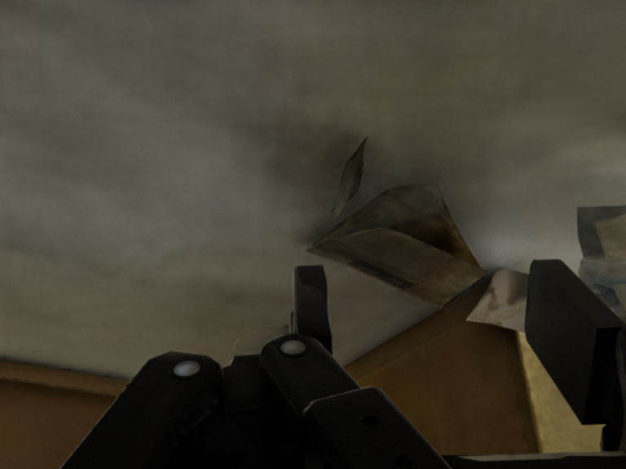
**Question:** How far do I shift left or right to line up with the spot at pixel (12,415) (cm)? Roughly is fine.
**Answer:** left 15 cm

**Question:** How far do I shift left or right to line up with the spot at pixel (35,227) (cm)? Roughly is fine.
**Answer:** left 11 cm

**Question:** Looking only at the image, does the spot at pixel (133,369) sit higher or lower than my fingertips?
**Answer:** lower

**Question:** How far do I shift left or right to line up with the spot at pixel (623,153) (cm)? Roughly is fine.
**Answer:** right 6 cm

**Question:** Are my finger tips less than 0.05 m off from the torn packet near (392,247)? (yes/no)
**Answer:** yes

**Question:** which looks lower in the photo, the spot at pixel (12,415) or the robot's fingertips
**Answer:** the spot at pixel (12,415)

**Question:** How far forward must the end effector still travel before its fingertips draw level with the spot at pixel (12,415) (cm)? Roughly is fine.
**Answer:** 10 cm

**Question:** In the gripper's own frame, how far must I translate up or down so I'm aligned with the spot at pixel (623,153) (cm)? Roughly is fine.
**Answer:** up 3 cm

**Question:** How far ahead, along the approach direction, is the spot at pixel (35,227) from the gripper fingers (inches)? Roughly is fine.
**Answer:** 2 in

